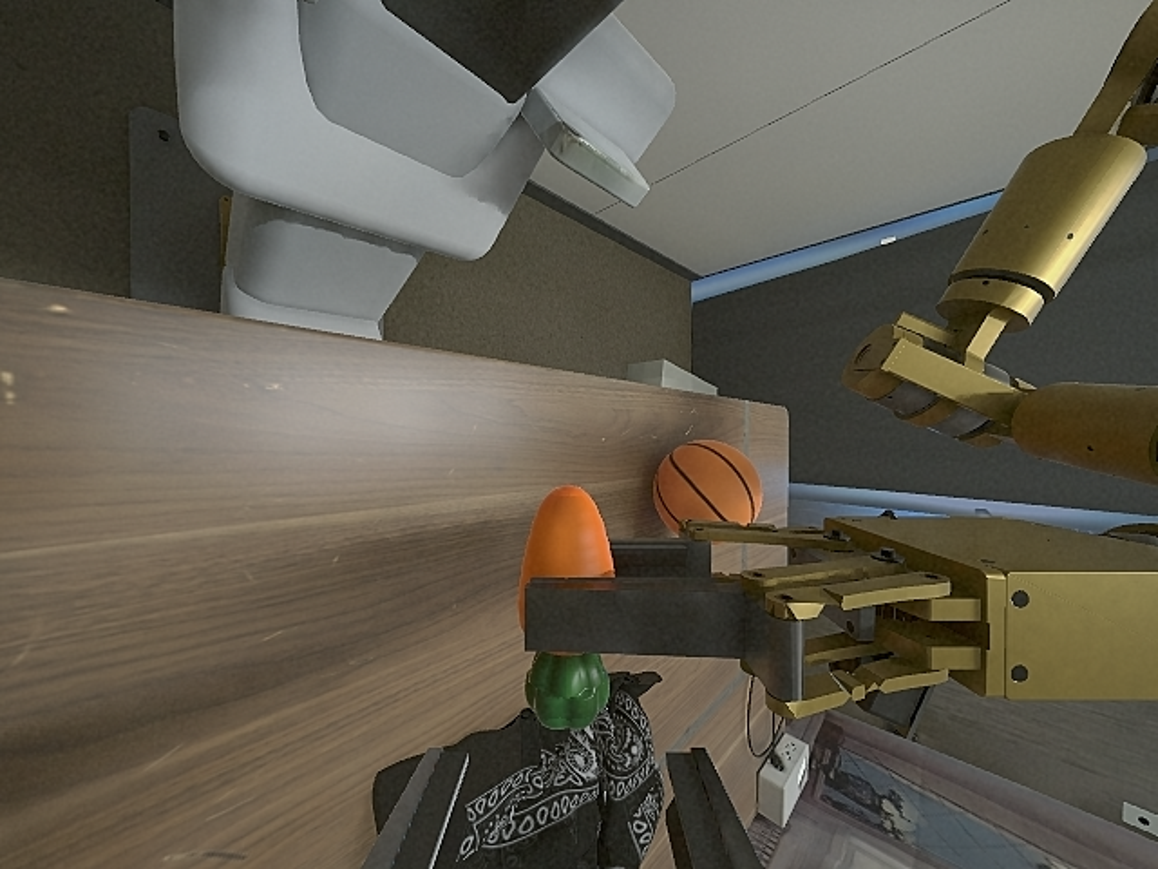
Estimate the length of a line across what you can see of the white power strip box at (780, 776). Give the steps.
Real size ≈ 15.3 cm
Opposite edges: (763, 814), (799, 738)
Size in the image = √((799 − 763)² + (814 − 738)²) = 84 px
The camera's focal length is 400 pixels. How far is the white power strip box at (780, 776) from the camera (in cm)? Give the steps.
Distance from the camera = focal length × real size ÷ size in the image = 400 × 15.3 ÷ 84 = 72.9 cm
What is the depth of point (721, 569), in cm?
61.1
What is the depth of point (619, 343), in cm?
180.8
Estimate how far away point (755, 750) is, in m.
0.713
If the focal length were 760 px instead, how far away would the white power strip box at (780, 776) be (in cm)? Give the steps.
Distance from the camera = focal length × real size ÷ size in the image = 760 × 15.3 ÷ 84 = 138.4 cm
